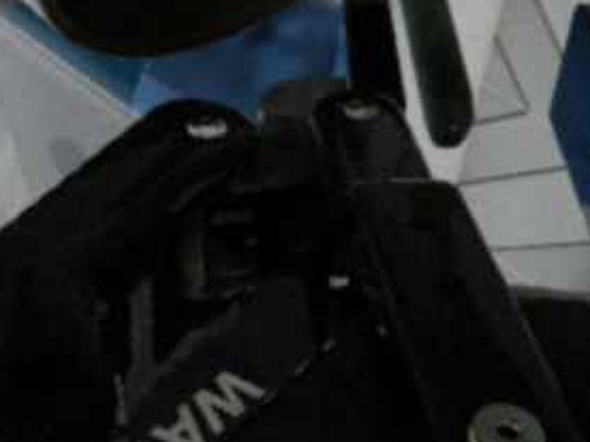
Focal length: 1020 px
If I'm looking through this camera, how far away is the dark green utensil @ (437, 88)? A rough figure will do.

Close to 18 centimetres.

Seen from the camera, which is farther off, the surface at (306, 135) or the surface at (75, 206)?

The surface at (306, 135) lies farther out.

Distance of the surface at (541, 244) from the lens? A rough figure will do.

The camera is 76 centimetres from the surface at (541, 244).

Depth of the surface at (65, 35) minus depth of the surface at (336, 257)? A rough figure will do.

Depth difference is 4 centimetres.

I want to know how far the surface at (212, 242) is from the camera. A rough figure will do.

Maybe 12 centimetres.

Estimate depth: the surface at (180, 248). A rough figure will do.

It's about 12 centimetres away.

